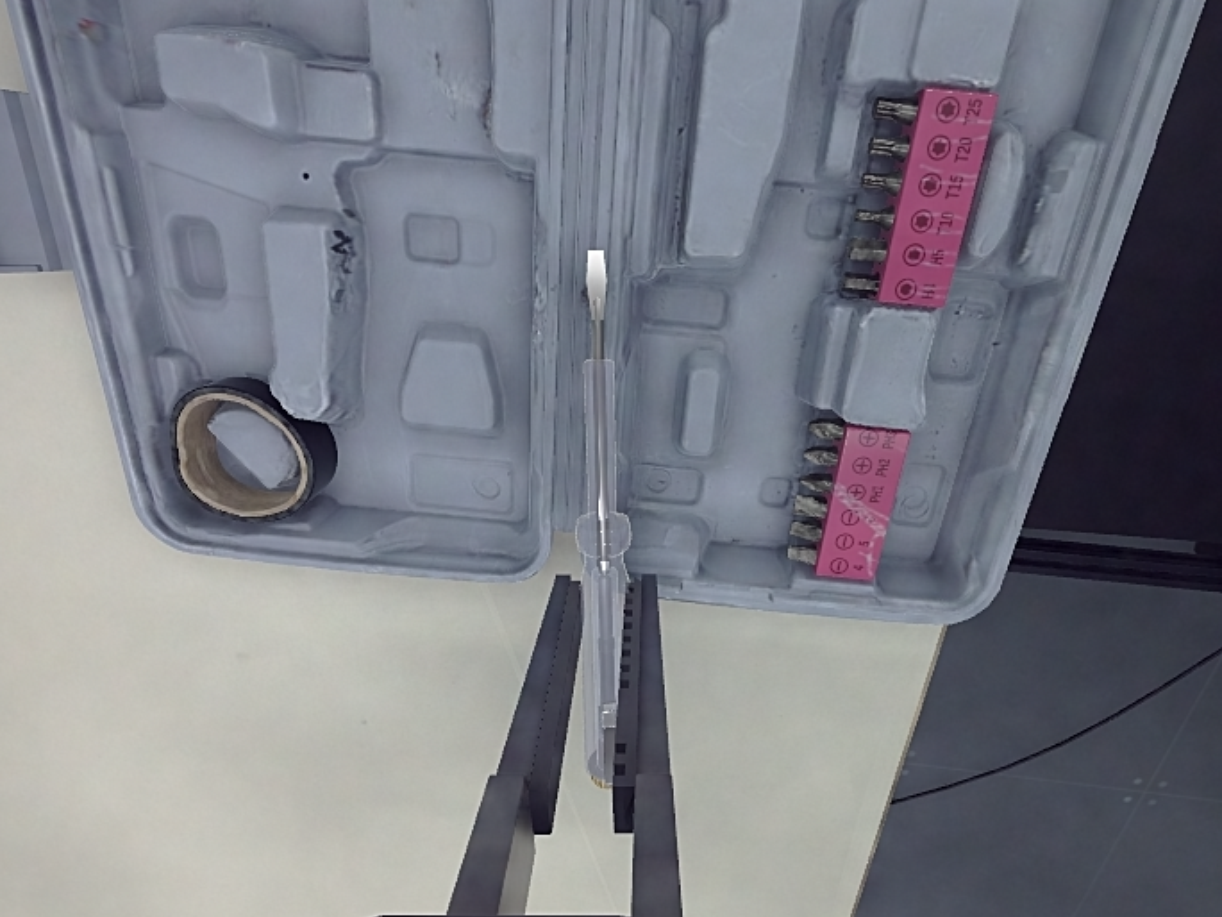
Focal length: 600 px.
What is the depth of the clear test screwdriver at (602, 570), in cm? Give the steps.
Physical size ≈ 13.0 cm
Edge pixels: (602, 250), (602, 787)
Size in the image = 787 − 250 = 537 px
Distance = focal length × physical size ÷ size in the image = 600 × 13.0 ÷ 537 = 14.5 cm
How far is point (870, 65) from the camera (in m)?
0.130
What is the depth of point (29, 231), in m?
0.141
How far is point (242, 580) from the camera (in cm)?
20.7
